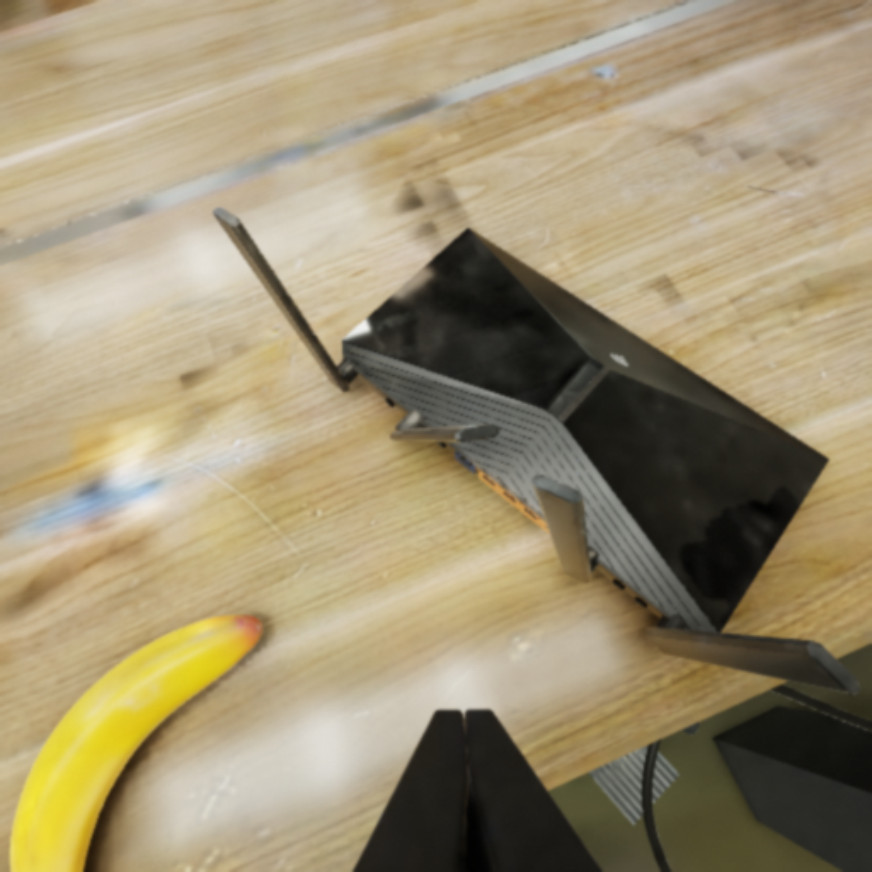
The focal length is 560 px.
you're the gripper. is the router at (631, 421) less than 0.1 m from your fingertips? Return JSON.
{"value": false}
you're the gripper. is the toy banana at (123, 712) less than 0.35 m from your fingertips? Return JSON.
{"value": true}
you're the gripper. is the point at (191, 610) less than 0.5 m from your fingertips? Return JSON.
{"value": true}
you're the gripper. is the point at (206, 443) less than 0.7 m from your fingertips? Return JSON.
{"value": true}
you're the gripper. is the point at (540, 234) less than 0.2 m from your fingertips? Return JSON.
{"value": false}
